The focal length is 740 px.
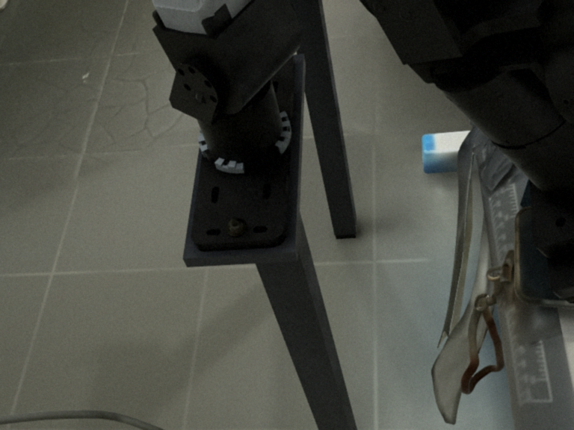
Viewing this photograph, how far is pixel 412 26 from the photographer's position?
0.321 m

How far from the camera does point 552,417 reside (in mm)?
450

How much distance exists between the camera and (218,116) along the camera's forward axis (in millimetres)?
516

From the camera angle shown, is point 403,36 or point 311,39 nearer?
point 403,36

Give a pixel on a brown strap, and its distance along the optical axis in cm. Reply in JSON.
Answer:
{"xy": [467, 386], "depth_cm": 60.0}

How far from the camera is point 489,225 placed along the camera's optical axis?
55.8cm

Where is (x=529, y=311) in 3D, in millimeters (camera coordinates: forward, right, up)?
(495, 163, -65)

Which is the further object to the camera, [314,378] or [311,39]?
[311,39]

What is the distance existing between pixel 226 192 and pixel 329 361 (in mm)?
375

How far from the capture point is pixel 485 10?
31.9 cm

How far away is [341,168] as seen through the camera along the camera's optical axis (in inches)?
51.29

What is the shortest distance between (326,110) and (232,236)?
686 millimetres

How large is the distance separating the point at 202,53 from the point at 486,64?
19.9cm

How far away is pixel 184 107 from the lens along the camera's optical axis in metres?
0.520

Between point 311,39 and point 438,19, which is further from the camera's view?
point 311,39

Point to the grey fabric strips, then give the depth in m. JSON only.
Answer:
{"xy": [466, 153], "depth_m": 0.622}

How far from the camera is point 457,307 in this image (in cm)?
72.6

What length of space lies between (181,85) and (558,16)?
270mm

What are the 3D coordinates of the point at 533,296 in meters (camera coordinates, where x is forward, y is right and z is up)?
(0.472, 0.157, -0.052)
